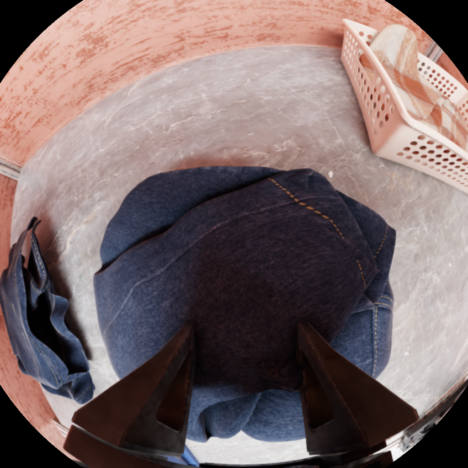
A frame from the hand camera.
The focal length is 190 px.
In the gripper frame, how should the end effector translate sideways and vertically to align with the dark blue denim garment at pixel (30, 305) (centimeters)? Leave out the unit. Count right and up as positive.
-29.5, -6.3

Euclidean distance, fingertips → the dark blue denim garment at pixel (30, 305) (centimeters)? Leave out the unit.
30.2

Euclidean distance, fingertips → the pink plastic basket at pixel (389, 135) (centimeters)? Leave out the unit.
22.2

